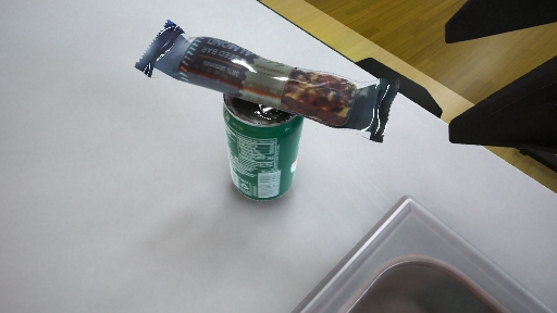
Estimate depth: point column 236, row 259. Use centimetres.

24.4cm.

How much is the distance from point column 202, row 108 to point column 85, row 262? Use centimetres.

17.9cm.

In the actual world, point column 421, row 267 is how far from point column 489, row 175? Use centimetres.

12.4cm.

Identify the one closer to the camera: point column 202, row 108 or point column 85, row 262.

Point column 85, row 262.

